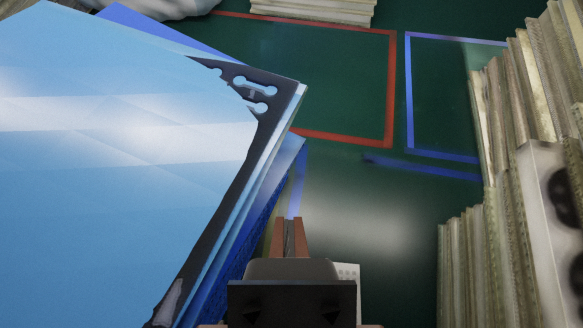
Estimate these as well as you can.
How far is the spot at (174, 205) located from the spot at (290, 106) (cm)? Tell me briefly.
The spot at (174, 205) and the spot at (290, 106) are 13.0 cm apart.
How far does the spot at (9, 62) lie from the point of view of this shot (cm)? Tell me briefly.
The z-distance from the camera to the spot at (9, 62) is 25.7 cm.
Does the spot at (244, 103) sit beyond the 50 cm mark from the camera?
No
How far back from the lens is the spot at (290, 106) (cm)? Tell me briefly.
Looking through the camera, the spot at (290, 106) is about 25.0 cm away.
